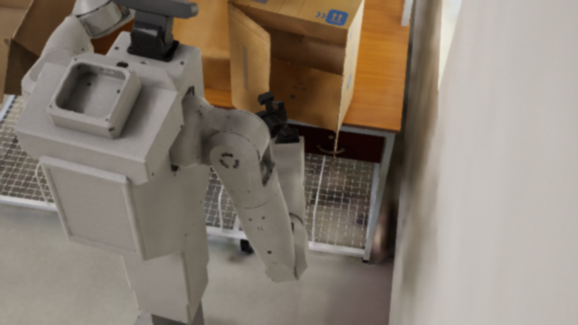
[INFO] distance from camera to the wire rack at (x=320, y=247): 10 ft.
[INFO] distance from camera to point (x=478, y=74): 5 ft.
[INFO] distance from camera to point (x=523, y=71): 4 ft.
